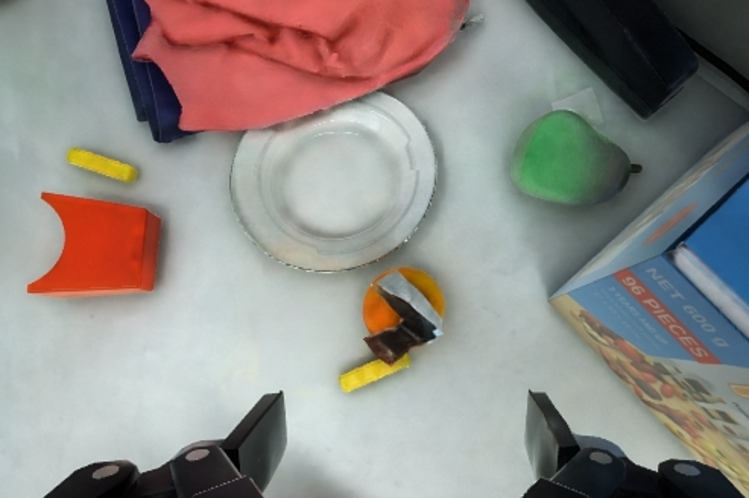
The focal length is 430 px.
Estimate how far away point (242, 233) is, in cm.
33.5
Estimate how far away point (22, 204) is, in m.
0.338
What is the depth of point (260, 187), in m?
0.324
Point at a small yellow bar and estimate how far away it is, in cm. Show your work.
Location: (104, 164)
Opposite edges: (66, 153), (135, 176)
Apparent size = √((135 - 66)² + (176 - 153)²) = 73 px
Physical size ≈ 5.5 cm
Distance from the camera = focal length · physical size / apparent size = 430 · 5.5 / 73 = 32.4 cm
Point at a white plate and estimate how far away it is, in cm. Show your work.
Location: (341, 196)
Opposite edges: (237, 219), (435, 158)
Apparent size = √((435 - 237)² + (219 - 158)²) = 207 px
Physical size ≈ 15.4 cm
Distance from the camera = focal length · physical size / apparent size = 430 · 15.4 / 207 = 32.0 cm
